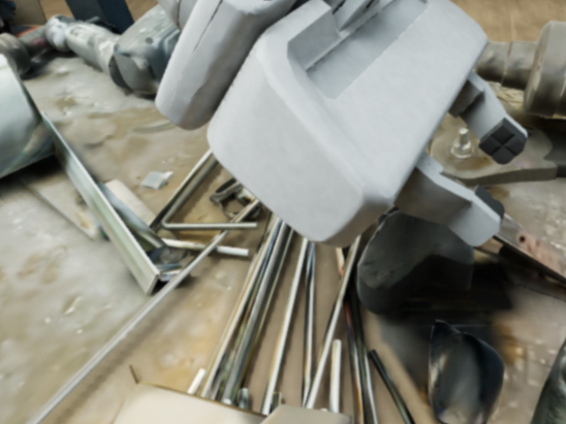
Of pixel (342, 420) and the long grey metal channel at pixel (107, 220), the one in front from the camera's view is pixel (342, 420).
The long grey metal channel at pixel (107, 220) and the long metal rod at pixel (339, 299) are 23.0 cm apart.
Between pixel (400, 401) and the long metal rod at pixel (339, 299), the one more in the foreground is pixel (400, 401).
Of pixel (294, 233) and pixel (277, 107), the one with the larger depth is pixel (294, 233).
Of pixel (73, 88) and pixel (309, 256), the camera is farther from pixel (73, 88).
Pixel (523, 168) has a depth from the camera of 50.7 cm.
